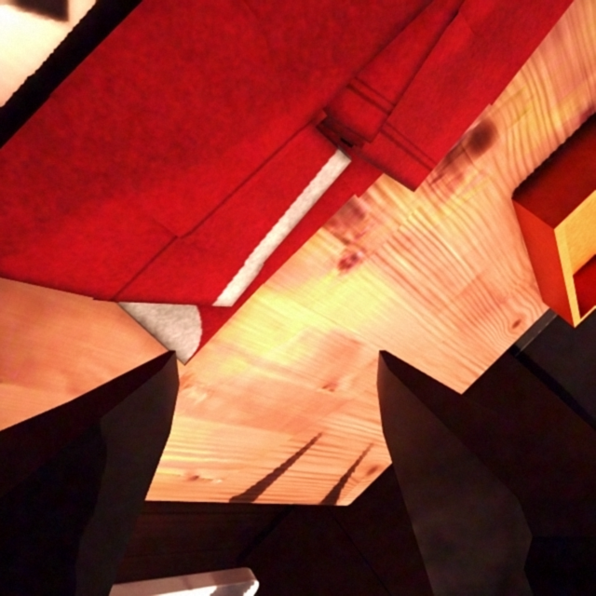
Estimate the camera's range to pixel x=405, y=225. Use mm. 392
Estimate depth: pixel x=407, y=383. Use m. 0.129
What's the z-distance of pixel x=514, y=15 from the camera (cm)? 29.5
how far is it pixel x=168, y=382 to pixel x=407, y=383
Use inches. 2.1
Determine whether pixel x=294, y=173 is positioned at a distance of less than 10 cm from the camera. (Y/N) N.
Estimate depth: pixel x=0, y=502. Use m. 0.082
